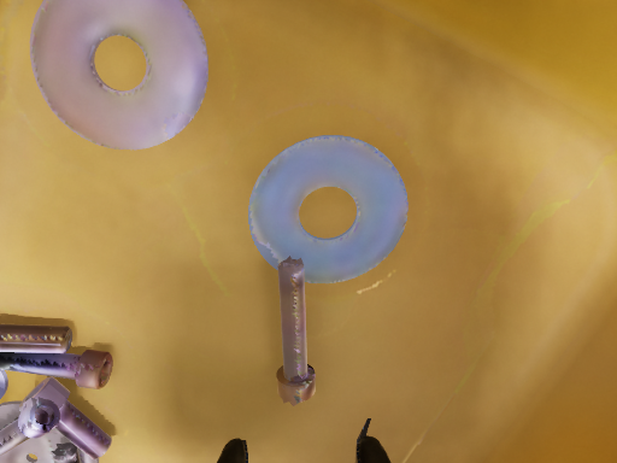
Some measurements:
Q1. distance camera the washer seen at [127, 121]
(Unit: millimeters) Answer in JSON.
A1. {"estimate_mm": 96}

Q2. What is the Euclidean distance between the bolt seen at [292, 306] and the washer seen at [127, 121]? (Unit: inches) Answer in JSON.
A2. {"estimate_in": 2.0}

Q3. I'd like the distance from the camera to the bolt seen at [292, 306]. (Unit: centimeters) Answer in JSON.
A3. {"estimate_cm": 10.4}

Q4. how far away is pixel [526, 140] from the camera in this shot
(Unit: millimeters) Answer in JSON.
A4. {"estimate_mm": 99}

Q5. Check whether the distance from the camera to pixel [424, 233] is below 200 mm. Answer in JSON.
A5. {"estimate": true}

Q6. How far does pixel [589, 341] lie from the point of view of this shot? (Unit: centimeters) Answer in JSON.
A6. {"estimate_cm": 10.8}

